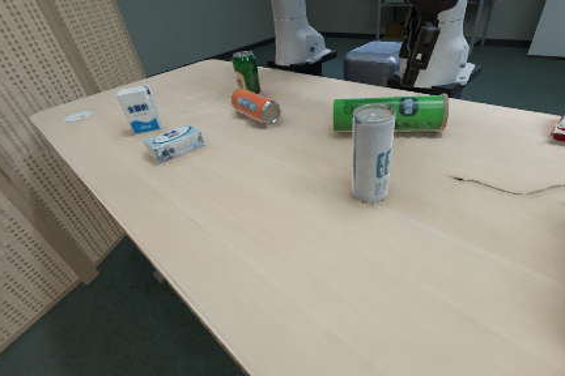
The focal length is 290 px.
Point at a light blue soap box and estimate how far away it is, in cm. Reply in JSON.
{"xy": [171, 144], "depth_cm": 58.7}
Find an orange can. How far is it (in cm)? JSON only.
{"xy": [259, 105], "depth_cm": 65.4}
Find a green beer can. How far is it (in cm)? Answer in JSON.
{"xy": [241, 68], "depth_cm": 79.0}
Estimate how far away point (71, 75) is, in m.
1.186
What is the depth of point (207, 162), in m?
0.575
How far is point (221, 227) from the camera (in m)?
0.422
